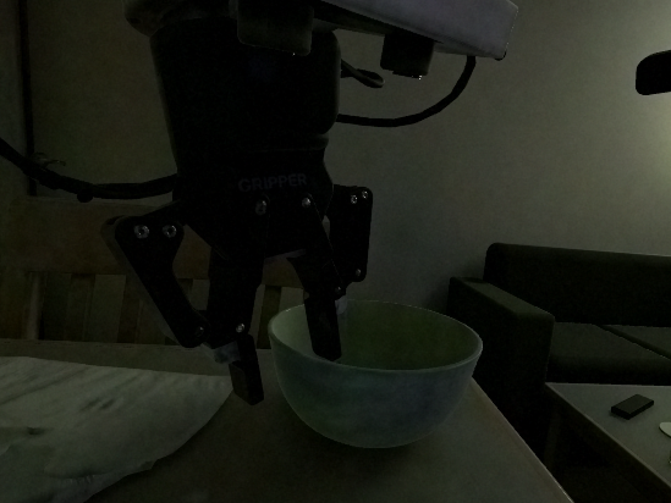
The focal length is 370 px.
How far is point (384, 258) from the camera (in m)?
1.90
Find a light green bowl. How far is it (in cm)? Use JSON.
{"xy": [410, 364], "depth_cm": 32.1}
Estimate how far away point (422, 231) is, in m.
1.91
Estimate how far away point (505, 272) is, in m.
1.77
